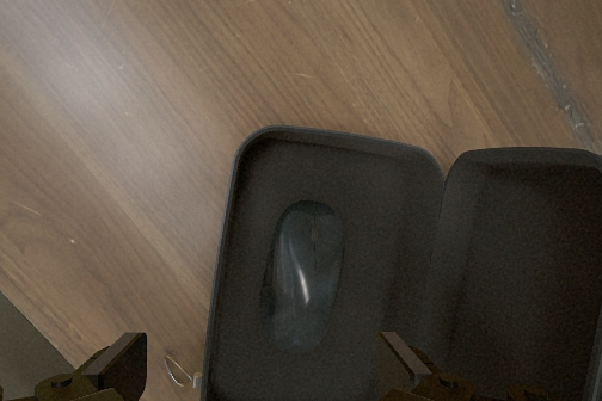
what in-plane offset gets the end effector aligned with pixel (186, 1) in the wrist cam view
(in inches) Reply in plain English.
2.3 inches left and 8.1 inches up in the gripper's own frame.

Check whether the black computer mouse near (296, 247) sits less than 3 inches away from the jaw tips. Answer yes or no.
No

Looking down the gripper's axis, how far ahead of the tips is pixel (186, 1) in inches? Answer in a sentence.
It's 5.2 inches.

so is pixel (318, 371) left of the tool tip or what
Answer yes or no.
No

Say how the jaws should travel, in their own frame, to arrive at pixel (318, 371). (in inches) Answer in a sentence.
In the end effector's own frame, reaching pixel (318, 371) takes a move of 1.7 inches right, 3.6 inches down and 7.4 inches forward.

